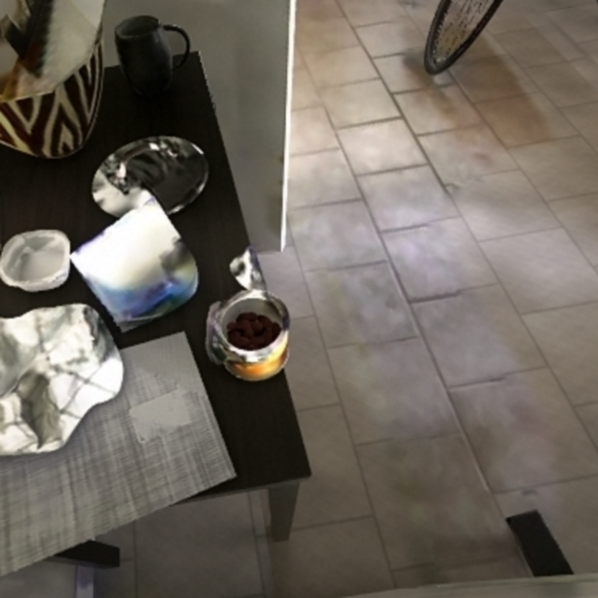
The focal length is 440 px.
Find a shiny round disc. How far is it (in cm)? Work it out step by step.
Location: (117, 182)
Edges: (94, 178), (207, 174)
Apparent size = √((207 − 94)² + (178 − 174)²) = 113 px
Physical size ≈ 18.0 cm
Distance = focal length × physical size ÷ apparent size = 440 × 18.0 ÷ 113 = 70.1 cm
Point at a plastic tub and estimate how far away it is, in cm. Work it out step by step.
Location: (30, 255)
Edges: (0, 260), (69, 260)
Apparent size = 69 − 0 = 69 px
Physical size ≈ 9.6 cm
Distance = focal length × physical size ÷ apparent size = 440 × 9.6 ÷ 69 = 61.2 cm
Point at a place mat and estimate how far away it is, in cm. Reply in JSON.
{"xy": [135, 434], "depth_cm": 49.4}
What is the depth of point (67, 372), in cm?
50.5
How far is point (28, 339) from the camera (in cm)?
52.7
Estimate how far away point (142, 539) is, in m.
1.149
